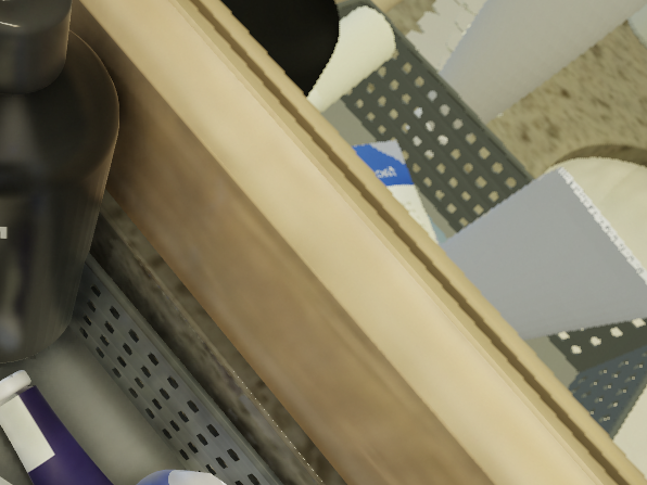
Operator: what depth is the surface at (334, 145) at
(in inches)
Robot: Roughly 5.6 in.
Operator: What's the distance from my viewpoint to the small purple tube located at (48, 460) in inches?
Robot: Roughly 8.2 in.
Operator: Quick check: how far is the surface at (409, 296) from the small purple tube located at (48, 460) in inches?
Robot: Roughly 5.8 in in a straight line.
